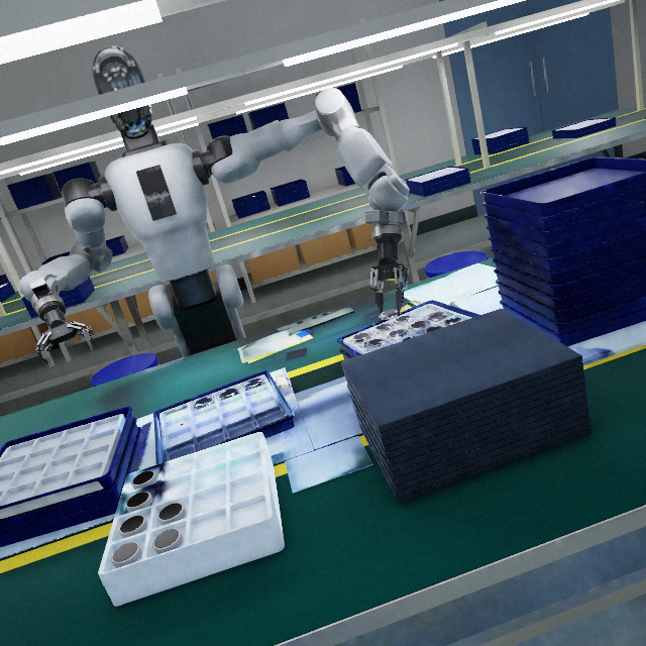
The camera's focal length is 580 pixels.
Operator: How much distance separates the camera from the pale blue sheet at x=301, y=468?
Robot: 105.1 cm
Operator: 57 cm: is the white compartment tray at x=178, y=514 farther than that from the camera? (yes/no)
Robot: Yes
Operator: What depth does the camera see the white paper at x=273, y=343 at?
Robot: 169.1 cm
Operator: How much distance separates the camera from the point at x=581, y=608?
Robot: 130.4 cm
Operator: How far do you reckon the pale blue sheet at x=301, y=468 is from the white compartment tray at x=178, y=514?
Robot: 23.6 cm
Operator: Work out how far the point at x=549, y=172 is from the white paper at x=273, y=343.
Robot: 86.5 cm
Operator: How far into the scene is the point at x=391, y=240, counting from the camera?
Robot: 142.0 cm
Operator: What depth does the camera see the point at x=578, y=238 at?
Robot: 111.8 cm
